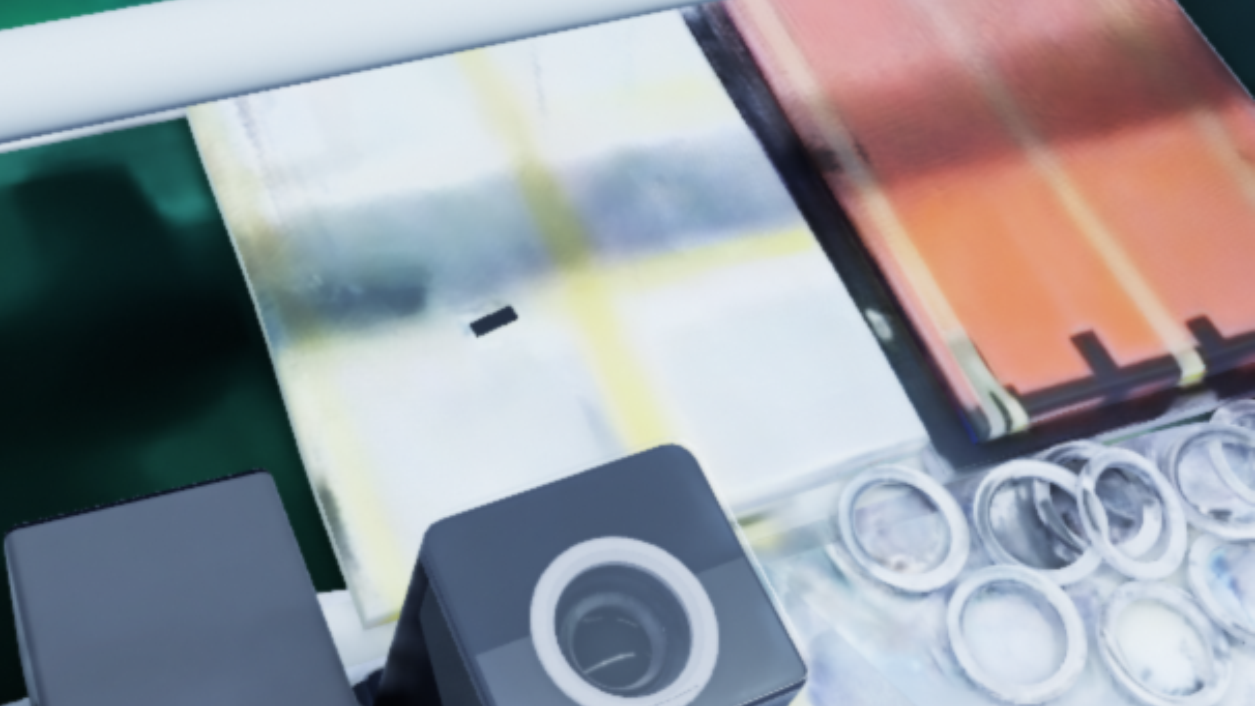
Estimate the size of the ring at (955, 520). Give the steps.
Physical span ≈ 8.5 cm
Opposite edges: (852, 478), (952, 578)
Apparent span = √((952 - 852)² + (578 - 478)²) = 141 px
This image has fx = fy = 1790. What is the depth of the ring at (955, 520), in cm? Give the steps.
Distance from the camera = focal length × physical span / apparent span = 1790 × 8.5 / 141 = 107.9 cm
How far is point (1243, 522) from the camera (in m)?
1.18
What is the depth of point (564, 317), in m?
1.18
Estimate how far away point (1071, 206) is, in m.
1.29
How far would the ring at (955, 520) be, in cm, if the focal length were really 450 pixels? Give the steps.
Distance from the camera = focal length × physical span / apparent span = 450 × 8.5 / 141 = 27.1 cm
